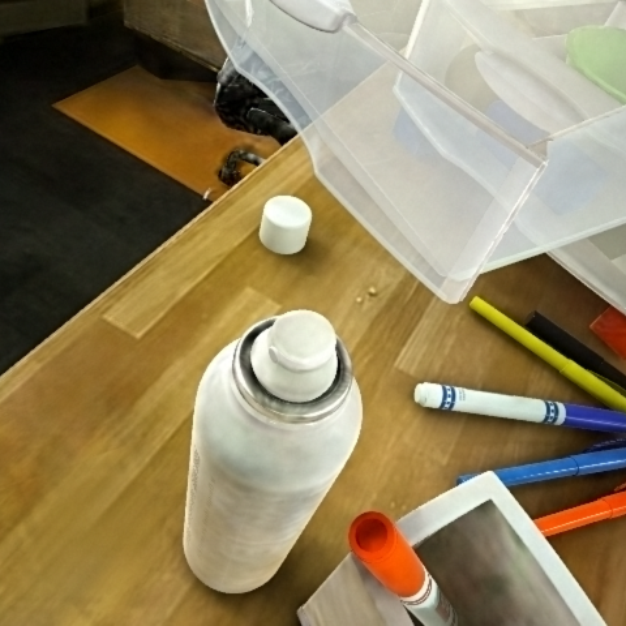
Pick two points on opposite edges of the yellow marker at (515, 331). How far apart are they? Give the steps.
Actual size ≈ 7.4 cm
Edge pixels: (472, 300), (565, 366)
Apparent size = √((565 - 472)² + (366 - 300)²) = 114 px
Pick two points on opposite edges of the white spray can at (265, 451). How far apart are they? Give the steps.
Actual size ≈ 4.6 cm
Edge pixels: (191, 445), (348, 458)
Apparent size = √((348 - 191)² + (458 - 445)²) = 158 px
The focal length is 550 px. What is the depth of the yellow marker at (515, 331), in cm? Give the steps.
Distance = focal length · actual size / apparent size = 550 · 7.4 / 114 = 35.7 cm
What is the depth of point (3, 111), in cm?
159.4
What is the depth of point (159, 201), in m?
1.49
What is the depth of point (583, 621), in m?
0.18
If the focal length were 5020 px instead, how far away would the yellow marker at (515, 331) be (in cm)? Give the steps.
Distance = focal length · actual size / apparent size = 5020 · 7.4 / 114 = 325.9 cm
